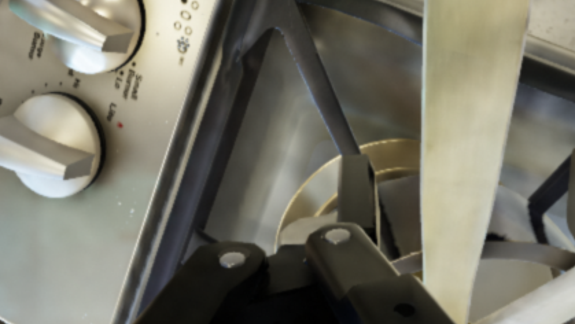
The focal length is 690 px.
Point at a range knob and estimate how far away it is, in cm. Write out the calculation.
Pixel: (50, 132)
Endpoints: (12, 114), (99, 174)
Size in the image = √((99 - 12)² + (174 - 114)²) = 106 px
True size ≈ 5.3 cm
Depth = focal length × true size / size in the image = 690 × 5.3 / 106 = 34.5 cm
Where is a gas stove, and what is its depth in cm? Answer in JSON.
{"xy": [261, 4], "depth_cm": 31.4}
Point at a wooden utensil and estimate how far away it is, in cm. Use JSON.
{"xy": [459, 168], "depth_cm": 19.7}
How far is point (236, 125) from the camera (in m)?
0.34
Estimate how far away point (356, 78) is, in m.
0.38
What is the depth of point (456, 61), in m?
0.17
